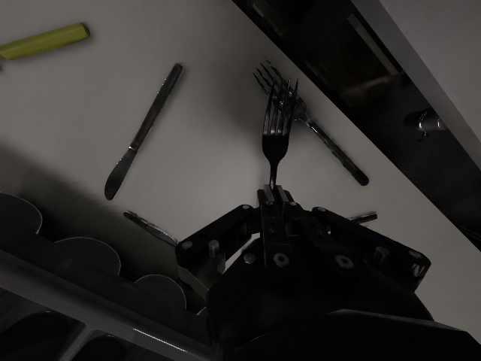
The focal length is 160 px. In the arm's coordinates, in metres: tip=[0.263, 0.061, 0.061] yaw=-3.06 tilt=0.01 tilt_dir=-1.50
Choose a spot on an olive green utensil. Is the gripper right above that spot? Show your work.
Olive green utensil: at (63, 37)
Spot straight below the gripper: (263, 174)
Offset right in the image ≈ -0.221 m
Offset up in the image ≈ 0.145 m
Image right, in the arm's axes = (cos(yaw), sin(yaw)) = (cos(-3.06), sin(-3.06)) = (-0.997, -0.082)
Image up, in the arm's axes = (-sin(yaw), cos(yaw)) = (0.082, -0.997)
Move = offset right × image right + offset up × image up = -0.221 × (-0.997, -0.082) + 0.145 × (0.082, -0.997) = (0.232, -0.126) m
New position = tip + move = (0.263, 0.061) + (0.232, -0.126) = (0.495, -0.065) m
Length of the move = √(0.232² + (-0.126)²) = 0.264 m
Lined up (within 0.02 m)? 0.264 ≥ 0.02, so no
